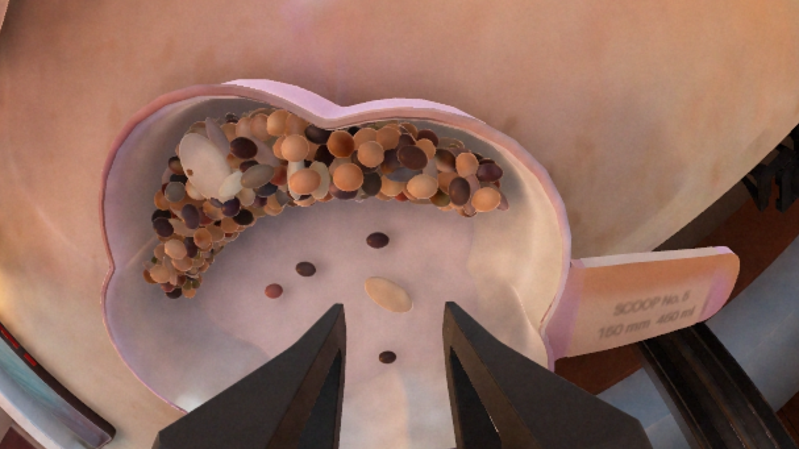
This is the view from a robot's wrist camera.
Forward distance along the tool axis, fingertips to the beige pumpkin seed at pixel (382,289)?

9 millimeters

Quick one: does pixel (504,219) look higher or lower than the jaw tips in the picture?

higher

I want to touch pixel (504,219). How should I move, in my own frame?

right: 34 millimeters, up: 32 millimeters, forward: 6 millimeters

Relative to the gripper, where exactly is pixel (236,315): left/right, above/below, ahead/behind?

left: 63 millimeters, down: 11 millimeters, forward: 12 millimeters

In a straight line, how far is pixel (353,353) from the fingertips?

36 millimeters

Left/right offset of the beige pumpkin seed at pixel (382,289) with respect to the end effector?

left: 4 millimeters

